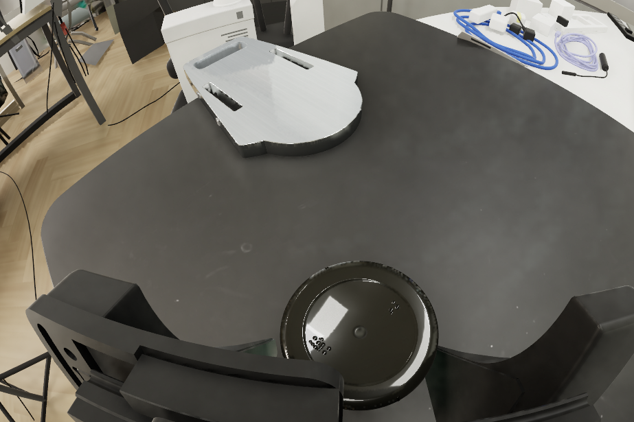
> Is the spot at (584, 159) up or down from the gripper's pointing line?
up
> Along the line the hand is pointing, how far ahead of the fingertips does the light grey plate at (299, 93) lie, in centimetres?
26.7
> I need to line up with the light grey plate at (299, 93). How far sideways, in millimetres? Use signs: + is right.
-65
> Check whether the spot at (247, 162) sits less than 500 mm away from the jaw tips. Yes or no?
Yes
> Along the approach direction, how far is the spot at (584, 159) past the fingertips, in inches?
8.5
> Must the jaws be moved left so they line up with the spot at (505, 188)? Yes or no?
No
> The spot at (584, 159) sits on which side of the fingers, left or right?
right
